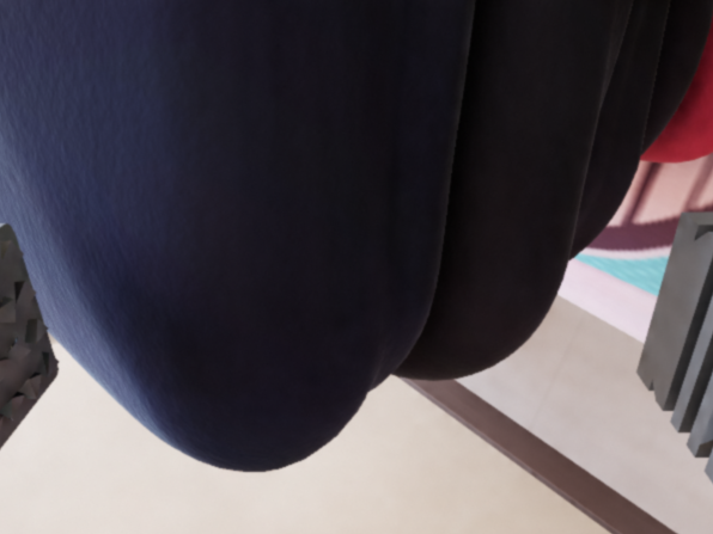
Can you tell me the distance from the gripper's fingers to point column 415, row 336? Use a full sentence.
From the fingertips, the distance to point column 415, row 336 comes to 0.7in.
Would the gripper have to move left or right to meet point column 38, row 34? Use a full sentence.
To center on point column 38, row 34, the arm must translate left.
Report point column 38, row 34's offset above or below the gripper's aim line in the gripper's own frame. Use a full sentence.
Relative to where the jaws point in the wrist view, point column 38, row 34 is 1.2in up.
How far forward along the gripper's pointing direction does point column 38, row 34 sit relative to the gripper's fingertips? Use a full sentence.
Point column 38, row 34 lies ahead of the gripper tips, along the gripper axis, by 0.3in.
